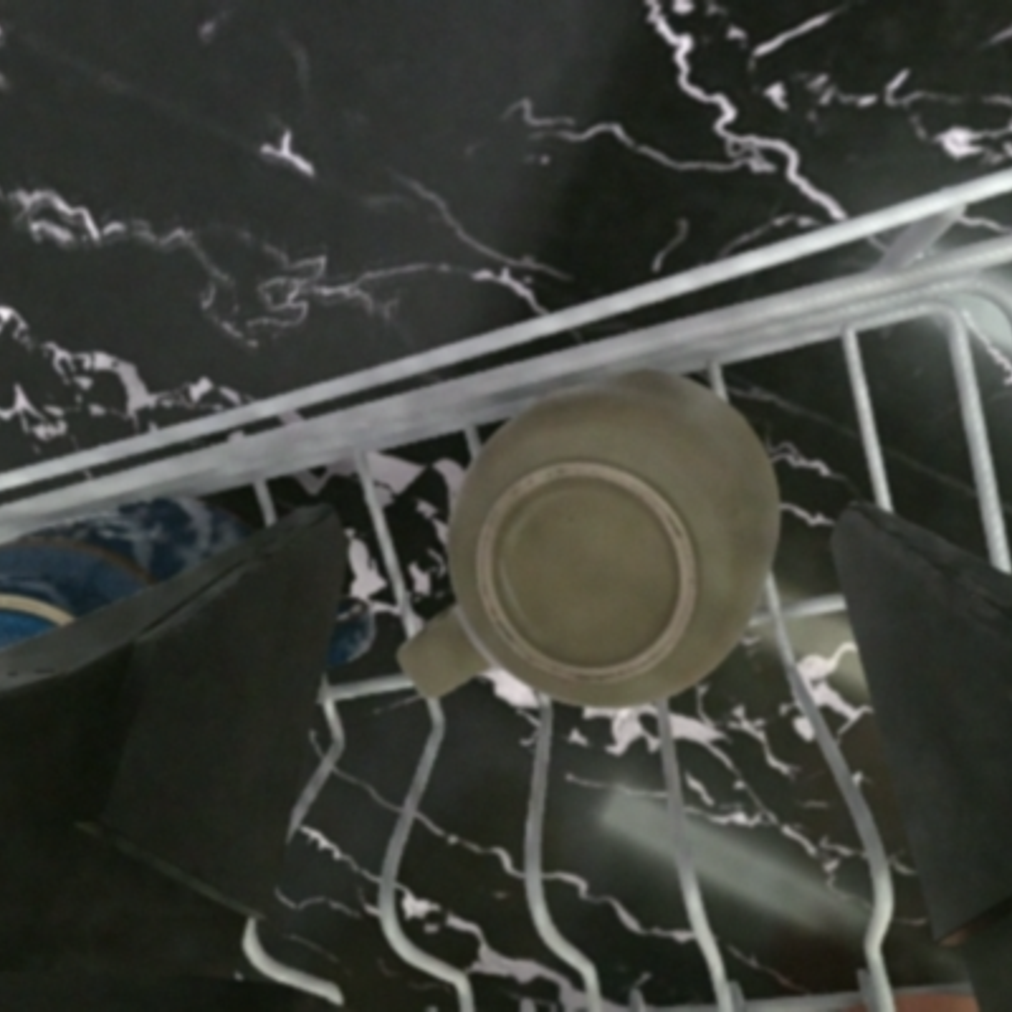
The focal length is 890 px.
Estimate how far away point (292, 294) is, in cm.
24.0
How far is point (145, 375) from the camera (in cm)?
25.4
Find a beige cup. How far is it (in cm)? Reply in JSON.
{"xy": [560, 535], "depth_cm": 15.9}
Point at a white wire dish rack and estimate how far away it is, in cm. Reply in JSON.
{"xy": [307, 446], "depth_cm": 19.1}
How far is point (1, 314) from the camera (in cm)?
25.9
